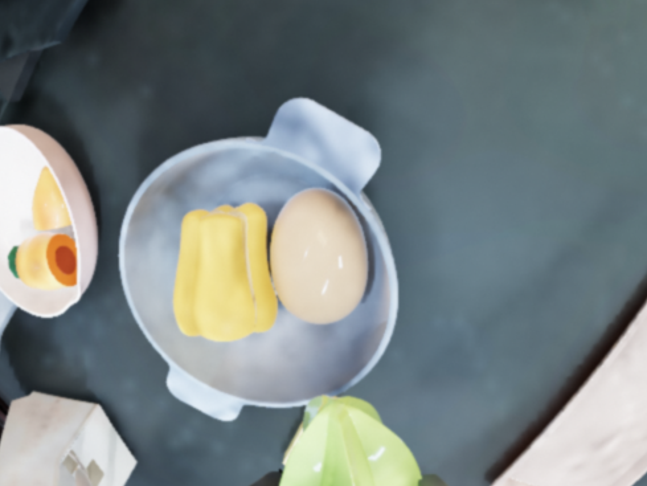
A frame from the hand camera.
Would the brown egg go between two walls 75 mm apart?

yes

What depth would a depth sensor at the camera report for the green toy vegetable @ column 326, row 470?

approximately 93 mm

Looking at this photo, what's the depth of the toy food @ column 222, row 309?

approximately 150 mm

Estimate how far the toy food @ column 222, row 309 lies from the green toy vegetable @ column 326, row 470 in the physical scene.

approximately 81 mm

